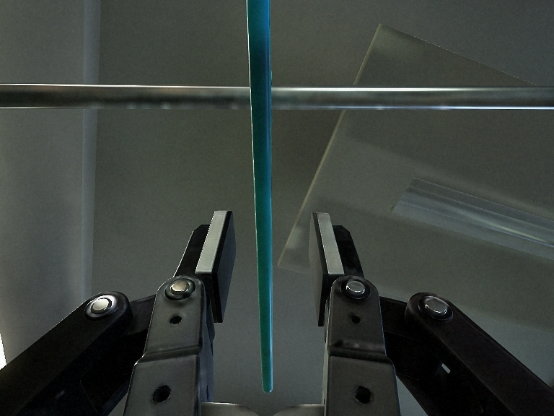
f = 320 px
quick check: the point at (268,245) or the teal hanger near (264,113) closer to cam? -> the teal hanger near (264,113)
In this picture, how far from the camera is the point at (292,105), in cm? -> 34.2 centimetres
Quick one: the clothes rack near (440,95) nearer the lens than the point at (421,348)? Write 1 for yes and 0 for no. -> 0
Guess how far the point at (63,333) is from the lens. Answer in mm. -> 72 millimetres
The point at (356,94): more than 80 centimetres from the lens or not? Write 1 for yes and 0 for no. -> 0
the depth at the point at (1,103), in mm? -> 338 millimetres
